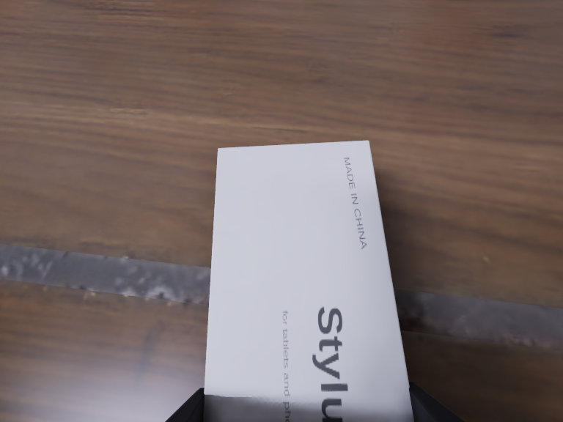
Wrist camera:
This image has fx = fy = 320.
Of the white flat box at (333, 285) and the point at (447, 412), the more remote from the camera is the white flat box at (333, 285).
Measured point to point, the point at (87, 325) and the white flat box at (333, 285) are 12.1 cm apart.
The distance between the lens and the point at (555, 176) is 16.3 cm.
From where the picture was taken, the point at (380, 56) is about 20.1 cm away.
